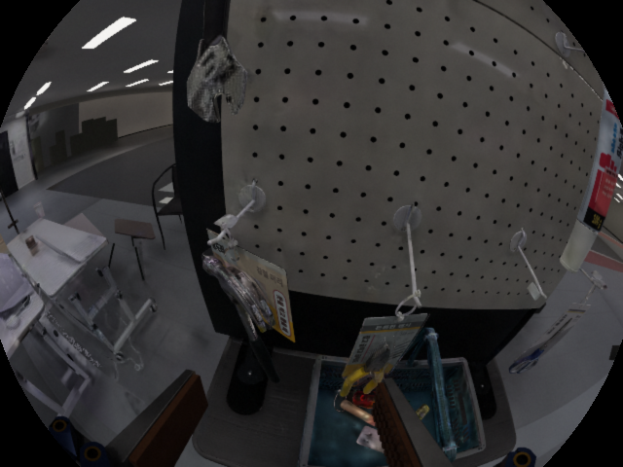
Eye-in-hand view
> Along the approach direction, how far must the gripper still advance to reach the packaged pliers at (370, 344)?
1. 12.9 centimeters
2. 25.1 centimeters
1
> What two moves in the plane normal to the approach direction would put the TCP in line with the point at (211, 436)?
1. left 18.5 centimeters, then down 33.4 centimeters
2. right 18.5 centimeters, then down 33.4 centimeters
3. right 18.5 centimeters, then up 33.4 centimeters
4. left 18.5 centimeters, then up 33.4 centimeters
1
> left shift needed to align gripper with the packaged pliers?
1. Yes
2. No
2
> How much higher or lower than the tool line is the hammer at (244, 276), as seen by the wrist camera?
1. up 2.6 centimeters
2. down 2.6 centimeters
1
> How far must you still advance to be level with the hammer?
1. 6.6 centimeters
2. 11.8 centimeters
3. 3.7 centimeters
4. 2.1 centimeters
2
> Which way to the point at (230, 253) from the tool tip, left or right?
1. left
2. right
1
